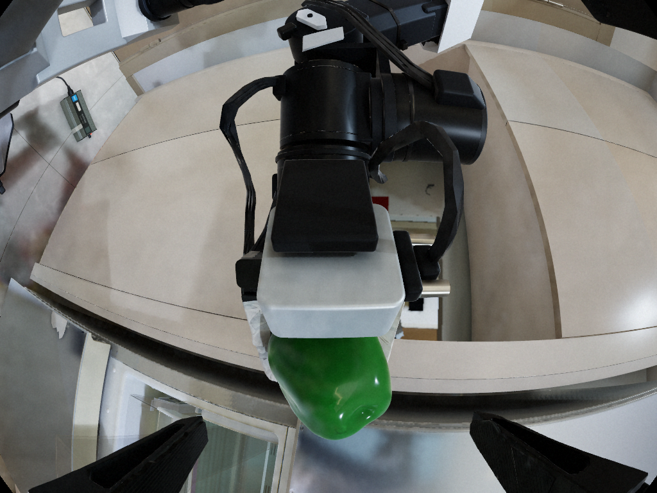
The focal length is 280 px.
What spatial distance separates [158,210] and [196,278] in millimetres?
236

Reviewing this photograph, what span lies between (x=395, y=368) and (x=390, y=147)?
29.7 centimetres

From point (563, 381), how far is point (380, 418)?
0.855 feet

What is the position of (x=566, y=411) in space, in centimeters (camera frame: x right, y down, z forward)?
(30.2, 21.0, 21.1)

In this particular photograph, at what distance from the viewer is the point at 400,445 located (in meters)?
0.197

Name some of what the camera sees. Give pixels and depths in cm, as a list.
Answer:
- cabinet door (510, 74): 55.7 cm
- charger (83, 121): 74.0 cm

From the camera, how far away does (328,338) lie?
146 mm

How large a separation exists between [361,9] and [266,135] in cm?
45.5

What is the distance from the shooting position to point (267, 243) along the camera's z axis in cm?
8.5

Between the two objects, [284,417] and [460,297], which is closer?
[284,417]

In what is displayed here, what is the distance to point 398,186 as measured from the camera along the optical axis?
43.66 inches

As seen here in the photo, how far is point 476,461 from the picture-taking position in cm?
17.2

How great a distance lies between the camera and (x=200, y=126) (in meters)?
0.668

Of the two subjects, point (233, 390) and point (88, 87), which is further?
point (88, 87)

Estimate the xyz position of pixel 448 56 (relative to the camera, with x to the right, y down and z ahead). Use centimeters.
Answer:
(41.6, -65.6, 73.5)

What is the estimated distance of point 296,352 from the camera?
143mm

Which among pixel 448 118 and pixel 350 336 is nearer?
pixel 350 336

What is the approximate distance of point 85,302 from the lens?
0.471 metres
